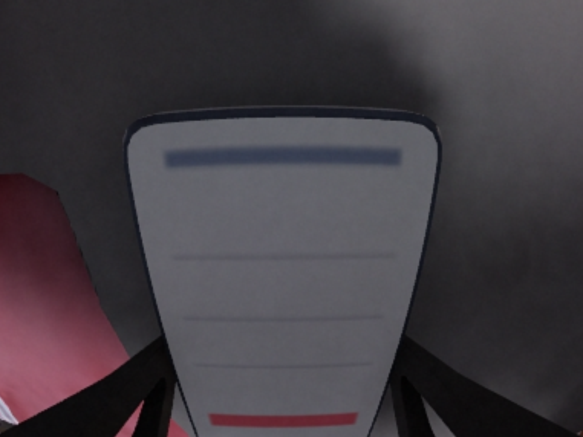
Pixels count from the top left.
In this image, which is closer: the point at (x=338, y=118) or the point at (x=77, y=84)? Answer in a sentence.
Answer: The point at (x=338, y=118) is nearer.
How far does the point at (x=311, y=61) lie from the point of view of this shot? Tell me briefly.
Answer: About 9.8 centimeters.
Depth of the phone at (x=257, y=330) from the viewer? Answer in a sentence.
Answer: I'd estimate 9.2 centimeters.
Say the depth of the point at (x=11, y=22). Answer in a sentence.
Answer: The point at (x=11, y=22) sits about 8.3 centimeters away.
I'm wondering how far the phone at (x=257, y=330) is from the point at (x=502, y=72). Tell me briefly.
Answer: About 12.0 centimeters.
